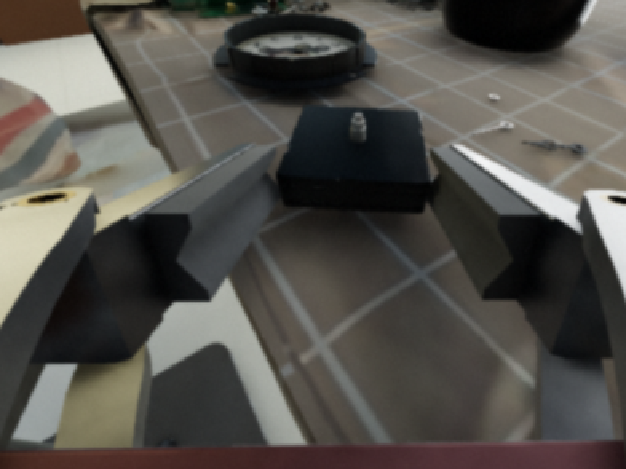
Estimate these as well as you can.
Input: Please compute the straight-line distance between the black square clock movement @ (315, 169) and the round black casing @ (511, 24).
Output: 242 mm.
Input: Figure out whether the black square clock movement @ (315, 169) or the round black casing @ (511, 24) is nearer the camera.
Output: The black square clock movement.
Input: Estimate the camera's range to the point at (109, 34).
Output: 301 mm.
